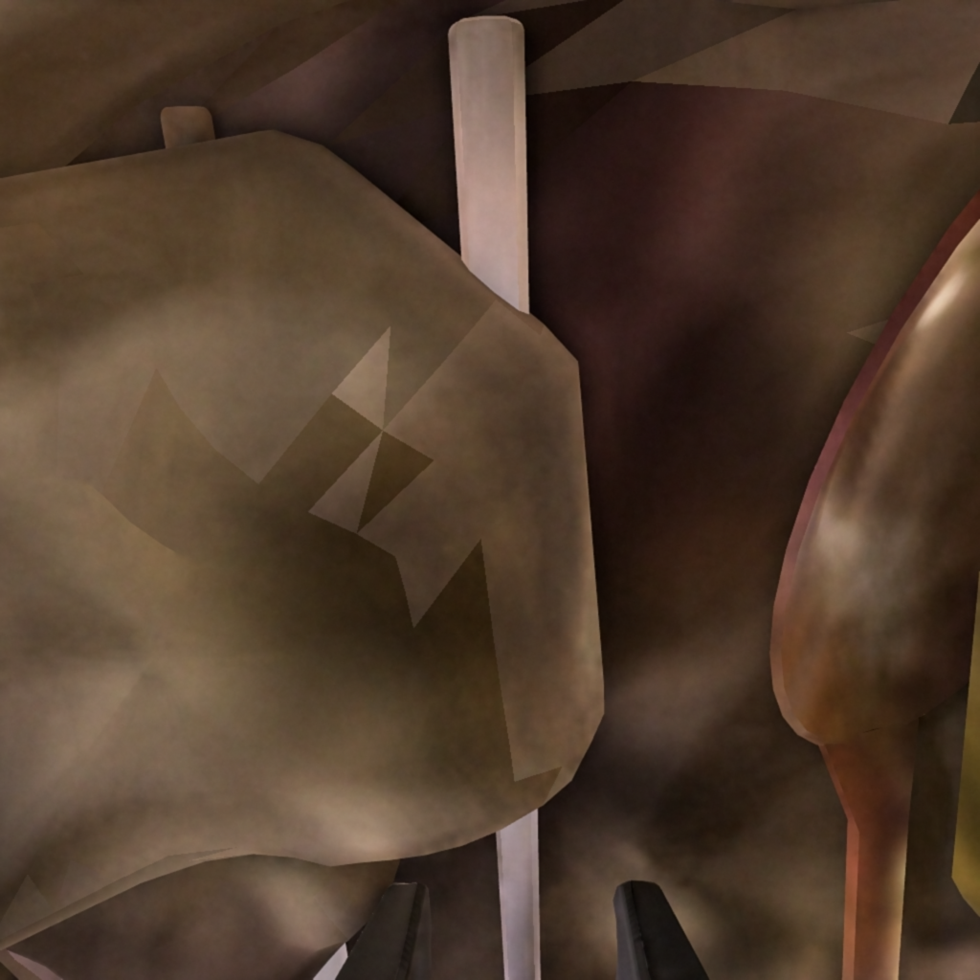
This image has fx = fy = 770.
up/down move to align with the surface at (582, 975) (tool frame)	0.023 meters down
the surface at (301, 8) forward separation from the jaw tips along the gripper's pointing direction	0.009 meters
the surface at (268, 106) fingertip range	0.095 meters
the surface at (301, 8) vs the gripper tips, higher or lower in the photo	higher
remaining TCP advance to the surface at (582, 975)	0.008 meters
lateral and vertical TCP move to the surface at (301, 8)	0.020 meters left; 0.100 meters up
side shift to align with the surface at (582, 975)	0.009 meters right
